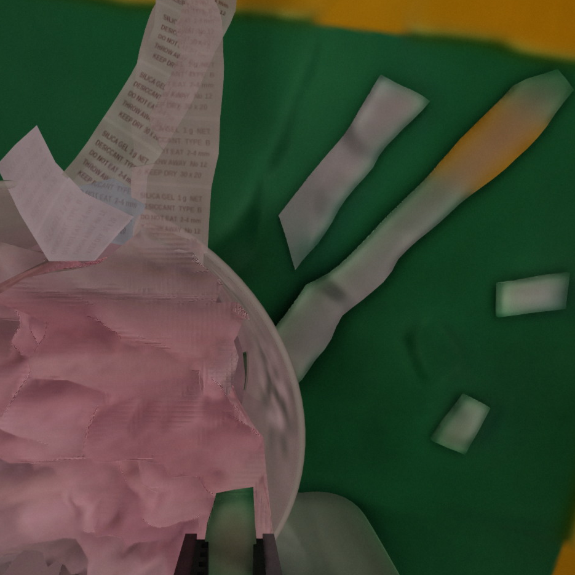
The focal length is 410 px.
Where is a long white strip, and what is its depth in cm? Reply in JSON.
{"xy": [344, 291], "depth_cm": 21.9}
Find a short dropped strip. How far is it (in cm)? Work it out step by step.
Pixel: (310, 227)
Endpoints: (286, 239), (405, 87)
Size in pixels = sqrt((405 - 286)**2 + (239 - 87)**2) = 193 px
Physical size ~ 9.4 cm
Distance = focal length * physical size / size in pixels = 410 * 9.4 / 193 = 20.0 cm
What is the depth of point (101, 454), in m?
0.14
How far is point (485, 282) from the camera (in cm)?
22.7
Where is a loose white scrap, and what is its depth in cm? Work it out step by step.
Pixel: (460, 438)
Endpoints: (447, 447), (474, 399)
Size in pixels = sqrt((474 - 447)**2 + (447 - 399)**2) = 55 px
Physical size ~ 3.5 cm
Distance = focal length * physical size / size in pixels = 410 * 3.5 / 55 = 26.1 cm
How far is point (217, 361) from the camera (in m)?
0.17
